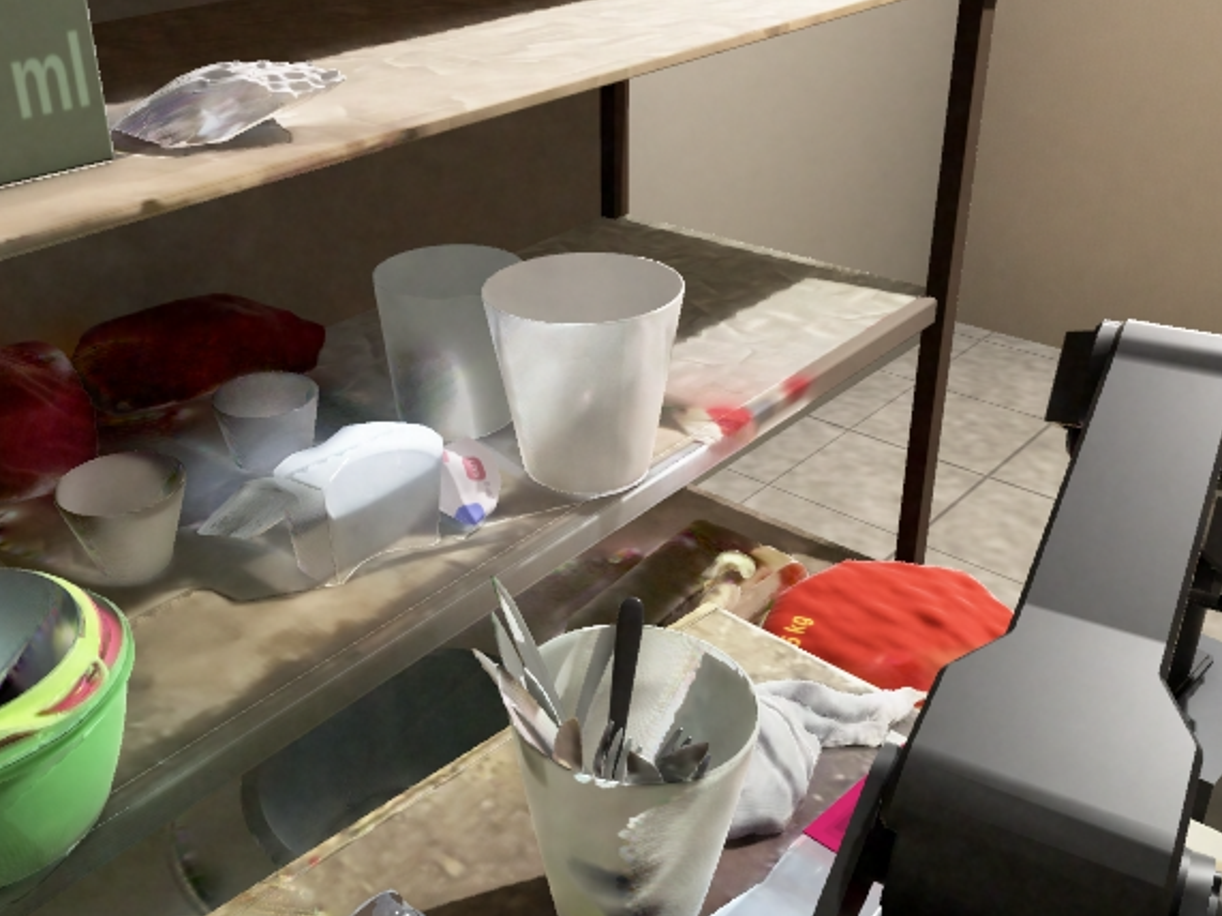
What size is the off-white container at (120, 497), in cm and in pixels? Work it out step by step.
Physical span ≈ 12.1 cm
Opposite edges: (118, 453), (118, 581)
Span in pixels = 581 - 453 = 128 px
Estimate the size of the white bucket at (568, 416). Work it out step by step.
Physical span ≈ 24.9 cm
Opposite edges: (583, 252), (583, 494)
Span in pixels = 494 - 252 = 242 px
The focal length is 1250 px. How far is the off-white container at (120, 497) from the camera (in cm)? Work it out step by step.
Distance = focal length × physical span / span in pixels = 1250 × 12.1 / 128 = 118.2 cm
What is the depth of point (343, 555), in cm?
109.6
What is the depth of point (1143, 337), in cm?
40.5
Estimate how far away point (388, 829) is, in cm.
66.2
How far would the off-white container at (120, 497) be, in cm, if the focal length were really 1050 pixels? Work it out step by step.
Distance = focal length × physical span / span in pixels = 1050 × 12.1 / 128 = 99.3 cm
